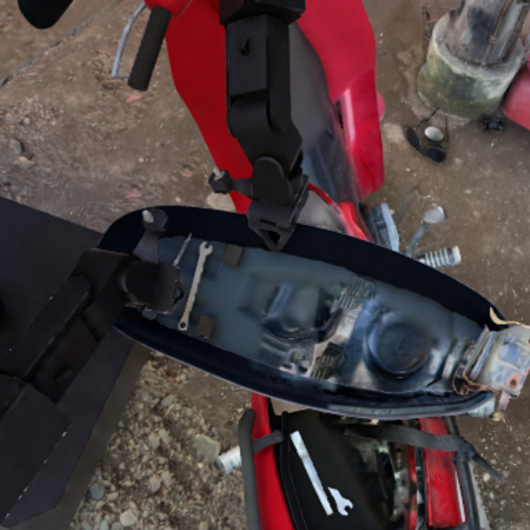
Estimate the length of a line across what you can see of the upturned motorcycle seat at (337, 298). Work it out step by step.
Real span ≈ 25.6 cm
Edges: (304, 406), (357, 237)
Apparent span = √((357 − 304)² + (406 − 237)²) = 177 px
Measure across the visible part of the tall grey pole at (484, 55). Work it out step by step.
Real span ≈ 25.1 cm
Edges: (430, 38), (518, 66)
Apparent span = √((518 − 430)² + (66 − 38)²) = 92 px
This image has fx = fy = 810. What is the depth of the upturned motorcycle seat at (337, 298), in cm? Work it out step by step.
Distance = focal length × real span / apparent span = 810 × 25.6 / 177 = 117.2 cm
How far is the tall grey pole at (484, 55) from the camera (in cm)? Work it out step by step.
Distance = focal length × real span / apparent span = 810 × 25.1 / 92 = 221.0 cm
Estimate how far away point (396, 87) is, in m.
2.331
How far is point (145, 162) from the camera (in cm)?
209.4
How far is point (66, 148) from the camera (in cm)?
208.2
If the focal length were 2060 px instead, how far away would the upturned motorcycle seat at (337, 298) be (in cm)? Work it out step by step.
Distance = focal length × real span / apparent span = 2060 × 25.6 / 177 = 297.9 cm
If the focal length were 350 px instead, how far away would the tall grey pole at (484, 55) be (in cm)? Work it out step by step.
Distance = focal length × real span / apparent span = 350 × 25.1 / 92 = 95.5 cm
